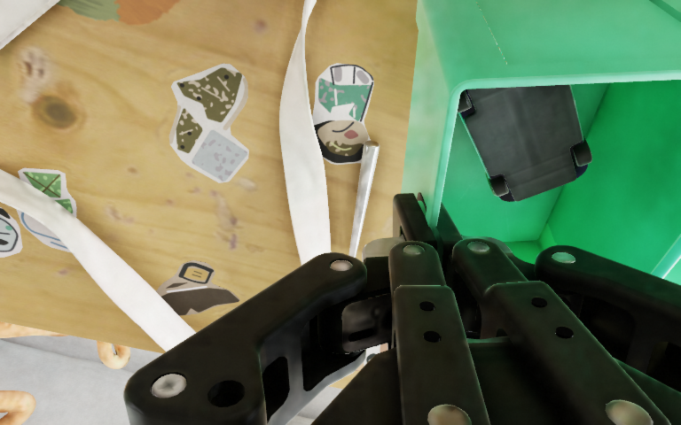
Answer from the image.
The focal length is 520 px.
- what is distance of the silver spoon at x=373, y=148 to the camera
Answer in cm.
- roughly 28.3cm
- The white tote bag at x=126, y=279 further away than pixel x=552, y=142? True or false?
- true
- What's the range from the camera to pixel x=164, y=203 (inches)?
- roughly 12.3in
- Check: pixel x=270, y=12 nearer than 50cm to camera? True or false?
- true
